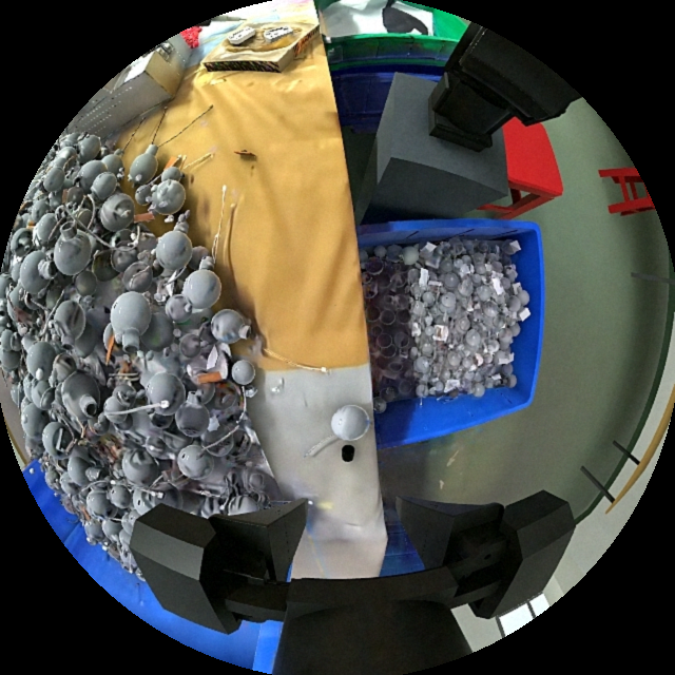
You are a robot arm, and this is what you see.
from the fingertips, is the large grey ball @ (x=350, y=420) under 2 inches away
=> no
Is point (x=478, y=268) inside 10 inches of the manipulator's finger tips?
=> no
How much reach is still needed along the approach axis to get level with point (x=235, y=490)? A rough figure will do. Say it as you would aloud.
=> four inches
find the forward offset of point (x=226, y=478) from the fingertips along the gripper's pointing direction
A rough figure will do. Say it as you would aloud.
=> three inches
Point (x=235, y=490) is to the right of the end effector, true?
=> no
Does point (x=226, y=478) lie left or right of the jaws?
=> left
